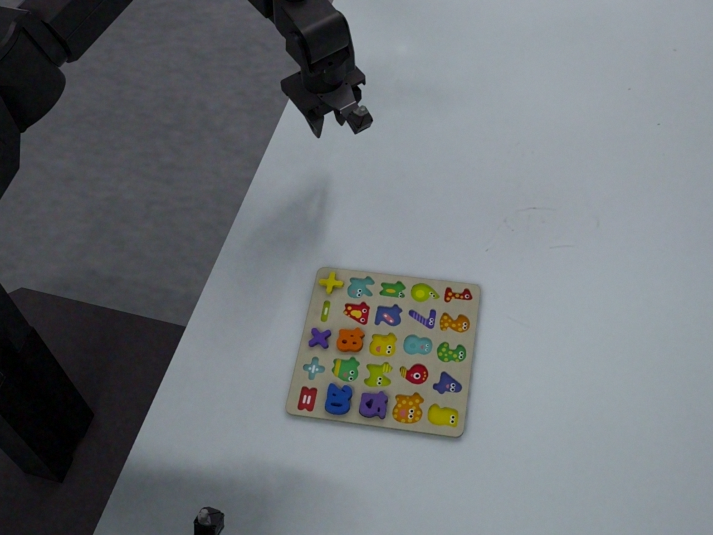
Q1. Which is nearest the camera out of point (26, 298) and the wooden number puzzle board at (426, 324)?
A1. The wooden number puzzle board at (426, 324)

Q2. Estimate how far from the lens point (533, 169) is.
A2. 1.40 metres

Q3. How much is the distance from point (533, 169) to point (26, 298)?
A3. 1.15 metres

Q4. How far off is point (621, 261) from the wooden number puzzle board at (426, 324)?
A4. 0.29 metres

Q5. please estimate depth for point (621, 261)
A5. 1.31 metres

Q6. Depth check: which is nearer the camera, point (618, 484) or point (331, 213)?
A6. Point (618, 484)

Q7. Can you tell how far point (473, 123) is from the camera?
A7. 1.46 metres

